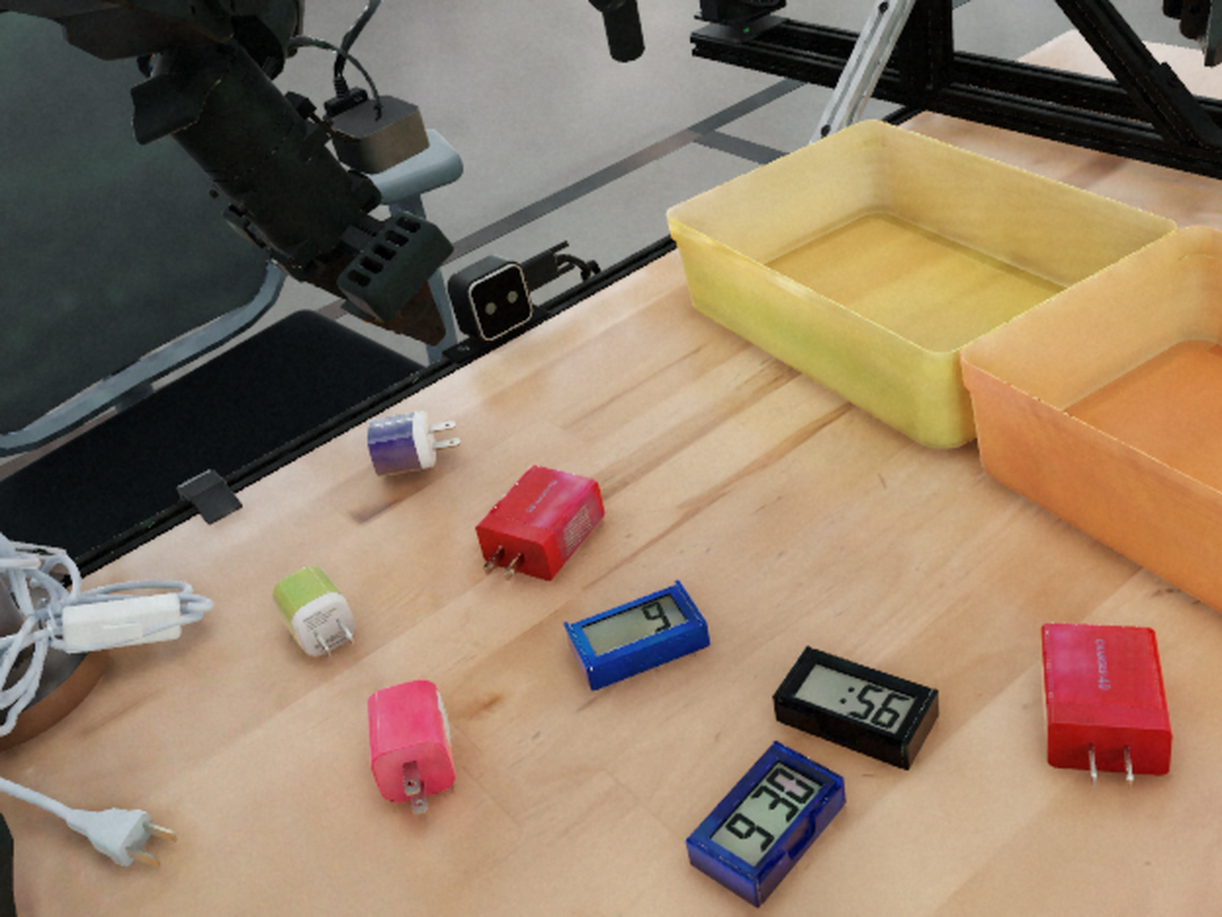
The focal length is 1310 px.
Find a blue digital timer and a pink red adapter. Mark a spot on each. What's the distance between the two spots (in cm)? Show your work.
Blue digital timer: at (607, 657), depth ≈ 60.2 cm
Pink red adapter: at (407, 749), depth ≈ 55.8 cm
Gap in the image plane ≈ 9.2 cm
Depth gap = 60.2 - 55.8 = 4.4 cm
Straight-line distance = √(gap in the image plane² + depth gap²) = √(9.2² + 4.4²) = 10.2 cm
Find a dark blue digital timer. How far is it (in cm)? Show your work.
Location: (781, 808)
Edges: (716, 881), (815, 761)
Size in pixels = √((815 - 716)² + (881 - 761)²) = 156 px
Actual size ≈ 6.3 cm
Depth = focal length × actual size / size in pixels = 1310 × 6.3 / 156 = 52.9 cm
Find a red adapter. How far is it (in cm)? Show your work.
Location: (566, 499)
Edges: (503, 566), (578, 475)
Size in pixels = √((578 - 503)² + (566 - 475)²) = 118 px
Actual size ≈ 6.3 cm
Depth = focal length × actual size / size in pixels = 1310 × 6.3 / 118 = 69.9 cm
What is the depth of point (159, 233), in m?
1.561
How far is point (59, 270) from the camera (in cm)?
149.9
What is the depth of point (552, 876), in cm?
52.8
